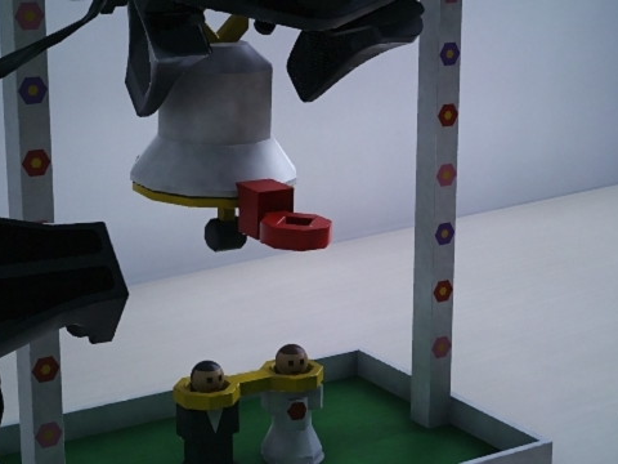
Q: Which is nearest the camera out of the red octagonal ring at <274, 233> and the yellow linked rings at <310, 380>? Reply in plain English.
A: the red octagonal ring
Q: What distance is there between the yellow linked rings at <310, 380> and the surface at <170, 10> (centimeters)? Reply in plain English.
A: Around 21.1 cm.
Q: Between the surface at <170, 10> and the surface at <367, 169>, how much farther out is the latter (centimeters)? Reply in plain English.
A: Looks like 57.3 cm.
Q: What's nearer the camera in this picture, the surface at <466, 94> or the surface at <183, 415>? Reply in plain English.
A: Should be the surface at <183, 415>.
